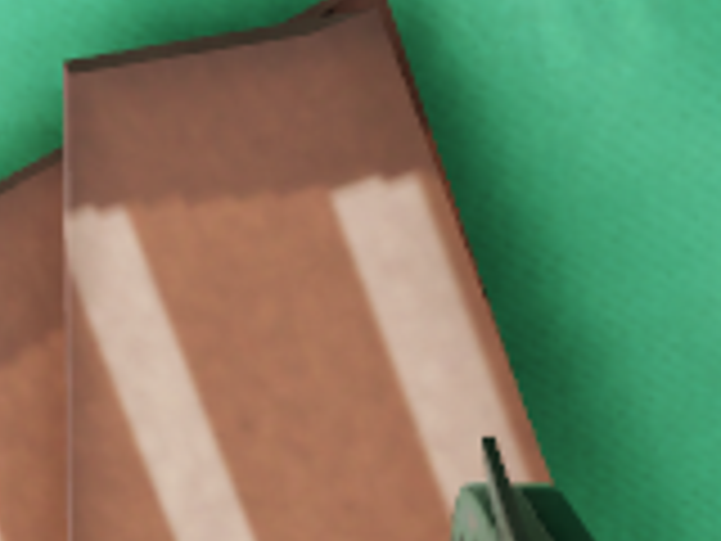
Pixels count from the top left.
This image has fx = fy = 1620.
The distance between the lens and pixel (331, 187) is 5.7 in.
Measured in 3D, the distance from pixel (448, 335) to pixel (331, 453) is 0.6 in.
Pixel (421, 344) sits 5.8 in from the camera.
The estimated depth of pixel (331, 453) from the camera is 6.0 in.
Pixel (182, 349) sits 6.0 in from the camera.
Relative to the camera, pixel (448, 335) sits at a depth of 5.8 in.
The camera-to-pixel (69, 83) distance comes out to 5.8 in.
